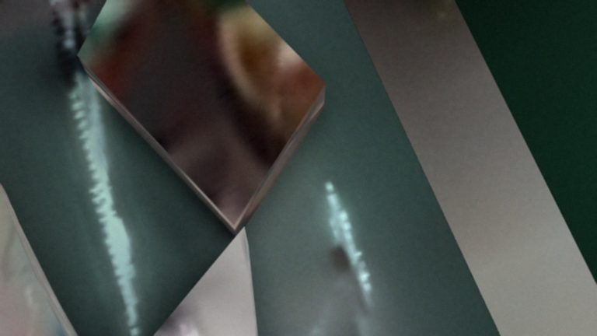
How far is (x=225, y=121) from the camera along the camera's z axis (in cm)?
38.8

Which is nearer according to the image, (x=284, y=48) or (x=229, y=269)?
(x=229, y=269)

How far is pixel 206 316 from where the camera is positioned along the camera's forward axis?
0.361 m

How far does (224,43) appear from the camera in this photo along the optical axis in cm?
39.3

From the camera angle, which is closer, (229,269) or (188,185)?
(229,269)

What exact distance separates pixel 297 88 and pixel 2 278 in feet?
0.427

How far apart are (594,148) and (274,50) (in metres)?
0.140

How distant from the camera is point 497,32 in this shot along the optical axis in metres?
0.433

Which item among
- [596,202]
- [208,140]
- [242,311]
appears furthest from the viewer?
[596,202]

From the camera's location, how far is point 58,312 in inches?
14.20

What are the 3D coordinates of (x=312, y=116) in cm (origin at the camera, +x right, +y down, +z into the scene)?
(0.6, -2.1, 40.7)

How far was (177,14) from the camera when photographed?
0.394 m

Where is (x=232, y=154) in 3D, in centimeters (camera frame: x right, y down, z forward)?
(-2.5, -0.5, 38.6)

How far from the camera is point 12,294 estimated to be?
339 mm

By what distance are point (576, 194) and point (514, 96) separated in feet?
0.157

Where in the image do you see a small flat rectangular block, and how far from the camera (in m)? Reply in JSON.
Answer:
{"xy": [219, 142], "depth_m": 0.386}

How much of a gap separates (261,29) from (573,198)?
144mm

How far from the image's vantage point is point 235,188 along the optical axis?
1.259 feet
